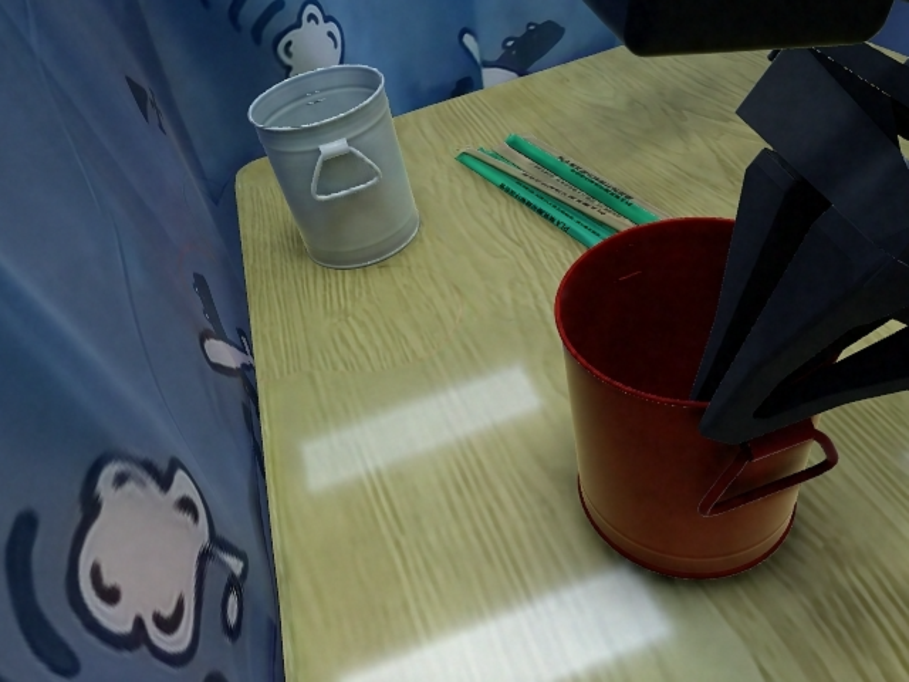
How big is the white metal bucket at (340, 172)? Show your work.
True size ≈ 15.1 cm
Opposite edges: (307, 72), (372, 265)
Apparent size = √((372 - 307)² + (265 - 72)²) = 204 px
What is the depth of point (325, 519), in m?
0.331
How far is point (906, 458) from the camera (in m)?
0.296
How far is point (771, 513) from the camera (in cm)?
24.2
